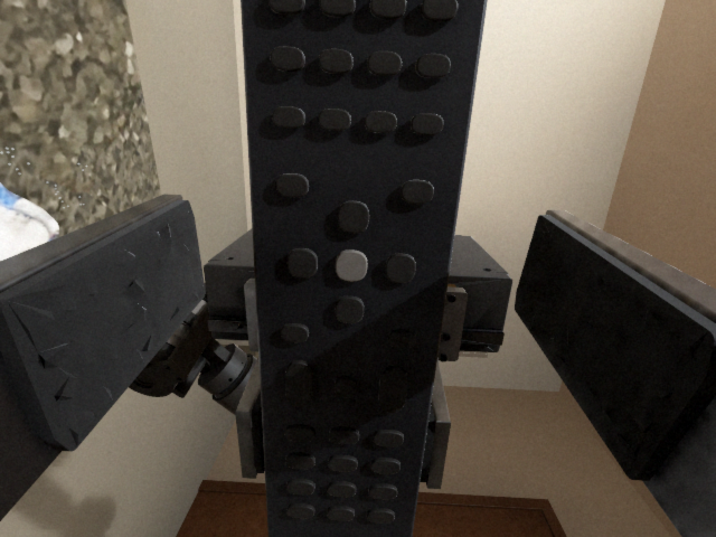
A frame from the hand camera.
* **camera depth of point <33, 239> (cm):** 17.7
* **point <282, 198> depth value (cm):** 7.5
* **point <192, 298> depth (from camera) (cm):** 7.9
